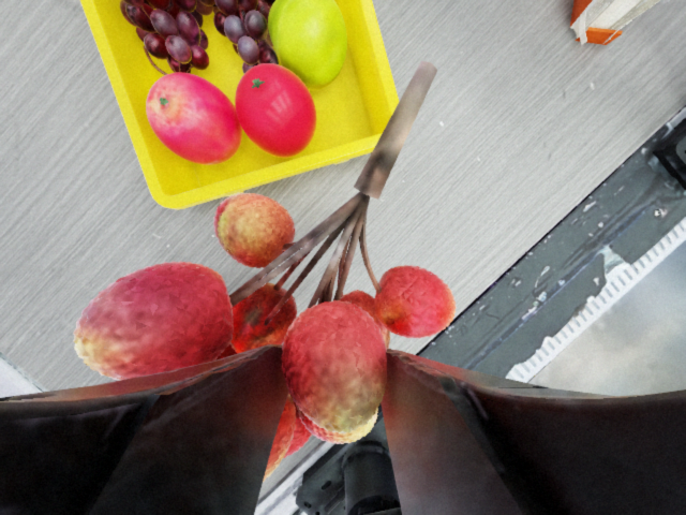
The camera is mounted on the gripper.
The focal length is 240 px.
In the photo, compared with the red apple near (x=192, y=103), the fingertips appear lower.
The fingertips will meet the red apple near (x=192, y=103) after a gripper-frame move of 0.13 meters left, 0.09 meters up and 0.18 meters forward.
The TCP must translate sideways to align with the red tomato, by 0.05 meters left.
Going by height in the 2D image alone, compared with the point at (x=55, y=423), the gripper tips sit higher.
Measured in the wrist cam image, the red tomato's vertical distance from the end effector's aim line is 0.08 meters up.
